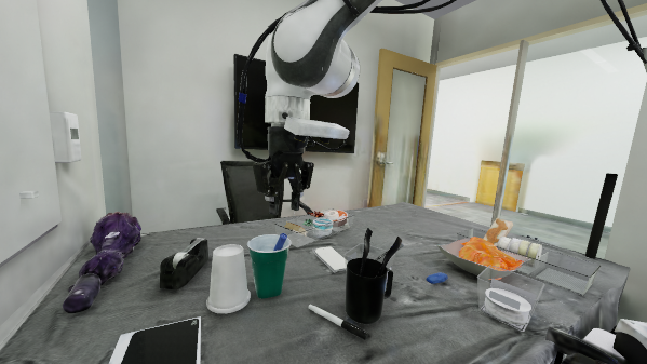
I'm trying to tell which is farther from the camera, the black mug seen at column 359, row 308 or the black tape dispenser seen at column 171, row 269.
the black tape dispenser
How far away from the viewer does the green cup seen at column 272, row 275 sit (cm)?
roughly 53.6 centimetres
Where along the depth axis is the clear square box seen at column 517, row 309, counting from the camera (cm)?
roughly 48.4 centimetres
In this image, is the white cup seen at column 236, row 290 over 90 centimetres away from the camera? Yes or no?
no
